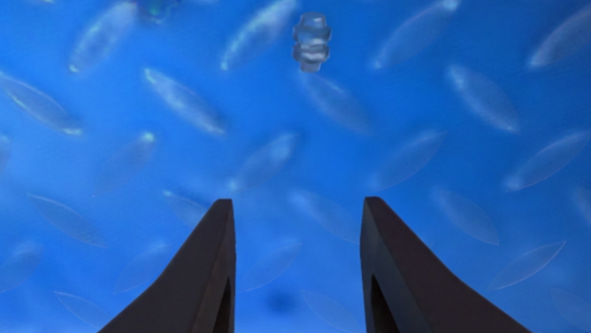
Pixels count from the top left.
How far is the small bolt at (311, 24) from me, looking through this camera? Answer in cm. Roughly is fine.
16
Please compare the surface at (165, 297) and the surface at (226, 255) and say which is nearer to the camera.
surface at (165, 297)
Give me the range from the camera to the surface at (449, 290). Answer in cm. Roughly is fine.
8
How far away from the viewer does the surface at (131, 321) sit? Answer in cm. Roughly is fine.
7
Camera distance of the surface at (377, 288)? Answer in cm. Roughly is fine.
11
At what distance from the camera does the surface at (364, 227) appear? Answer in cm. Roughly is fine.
12
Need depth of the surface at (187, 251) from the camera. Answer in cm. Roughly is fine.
9
